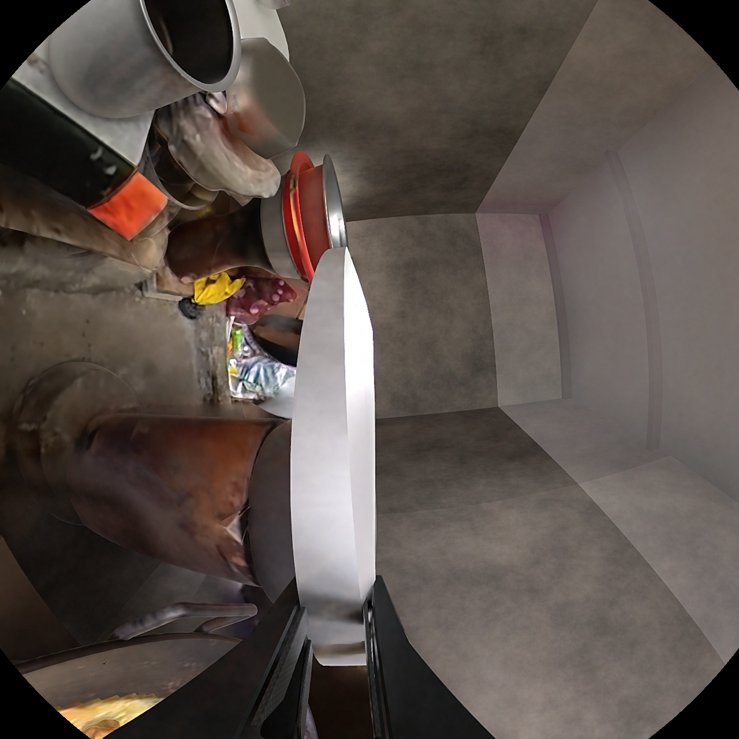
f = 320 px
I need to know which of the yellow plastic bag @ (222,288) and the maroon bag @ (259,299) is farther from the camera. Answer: The maroon bag.
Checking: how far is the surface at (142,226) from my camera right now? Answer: About 43.2 cm.
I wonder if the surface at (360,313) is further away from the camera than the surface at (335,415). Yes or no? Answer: Yes.
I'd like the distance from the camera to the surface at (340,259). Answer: About 11.0 cm.
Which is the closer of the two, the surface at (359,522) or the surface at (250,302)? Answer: The surface at (359,522).
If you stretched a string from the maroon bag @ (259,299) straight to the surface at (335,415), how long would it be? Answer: About 172.0 cm.
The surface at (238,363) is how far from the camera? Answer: About 180.1 cm.
